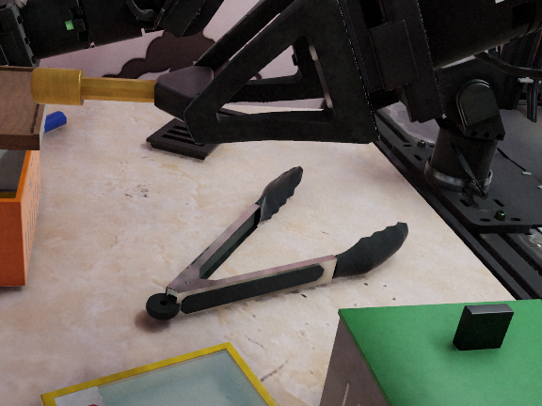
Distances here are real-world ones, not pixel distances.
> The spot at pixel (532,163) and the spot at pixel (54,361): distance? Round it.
0.64 metres.
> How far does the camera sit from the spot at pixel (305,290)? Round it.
0.50 metres.
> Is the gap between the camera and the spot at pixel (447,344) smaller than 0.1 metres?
No.
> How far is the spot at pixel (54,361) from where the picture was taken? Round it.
0.39 metres.
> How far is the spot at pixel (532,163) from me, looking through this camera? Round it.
0.81 metres.
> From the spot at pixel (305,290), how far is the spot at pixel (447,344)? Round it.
0.17 metres.
